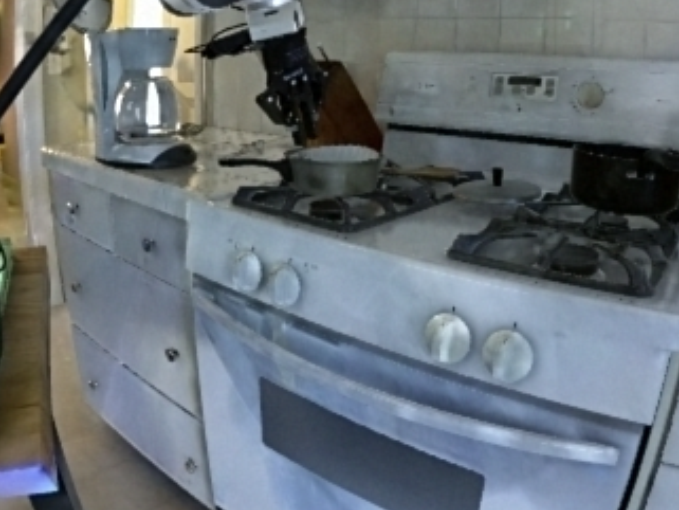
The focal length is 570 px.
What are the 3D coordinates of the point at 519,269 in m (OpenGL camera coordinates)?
(0.205, -0.021, -0.630)

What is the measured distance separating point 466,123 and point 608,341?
70.1 cm

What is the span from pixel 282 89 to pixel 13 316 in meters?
0.493

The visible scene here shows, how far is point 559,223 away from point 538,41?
51.8 cm

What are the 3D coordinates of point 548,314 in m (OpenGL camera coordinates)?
(0.215, -0.067, -0.561)

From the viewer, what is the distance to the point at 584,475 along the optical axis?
1.852 feet

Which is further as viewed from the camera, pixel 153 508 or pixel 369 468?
pixel 153 508

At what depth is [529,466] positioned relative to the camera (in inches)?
23.93

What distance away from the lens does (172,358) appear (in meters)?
1.147

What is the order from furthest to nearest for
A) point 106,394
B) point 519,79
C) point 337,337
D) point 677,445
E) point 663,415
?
1. point 106,394
2. point 519,79
3. point 337,337
4. point 677,445
5. point 663,415

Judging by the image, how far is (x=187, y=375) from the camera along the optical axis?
116.7 cm

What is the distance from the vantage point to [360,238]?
0.767 meters

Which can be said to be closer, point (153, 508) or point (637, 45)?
point (637, 45)

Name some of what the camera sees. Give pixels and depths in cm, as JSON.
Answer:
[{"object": "kitchen appliance", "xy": [155, 45], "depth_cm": 109.2}, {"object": "counter drawer", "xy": [94, 274], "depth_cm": 136.1}]

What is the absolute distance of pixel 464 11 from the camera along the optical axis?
1.191 m

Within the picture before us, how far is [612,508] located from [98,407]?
58.51 inches

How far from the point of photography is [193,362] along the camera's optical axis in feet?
3.717

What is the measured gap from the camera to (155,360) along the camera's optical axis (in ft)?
4.096
